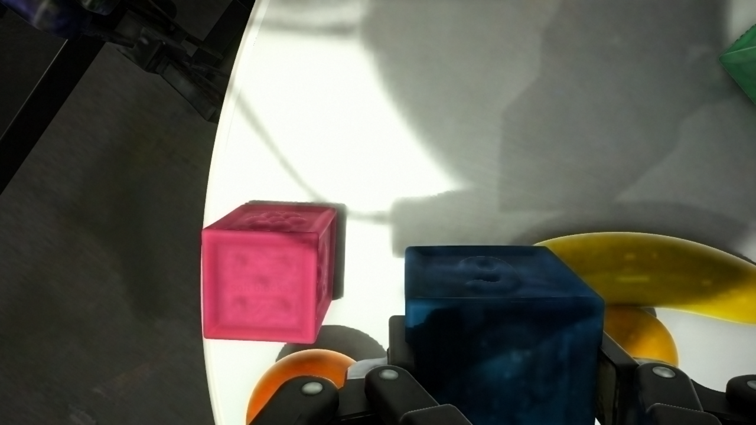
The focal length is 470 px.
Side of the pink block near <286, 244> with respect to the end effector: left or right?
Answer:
left
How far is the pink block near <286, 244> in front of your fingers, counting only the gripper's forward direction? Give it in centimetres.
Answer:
5.6
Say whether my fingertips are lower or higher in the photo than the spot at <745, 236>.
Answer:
lower
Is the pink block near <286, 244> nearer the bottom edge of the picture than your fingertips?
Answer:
no
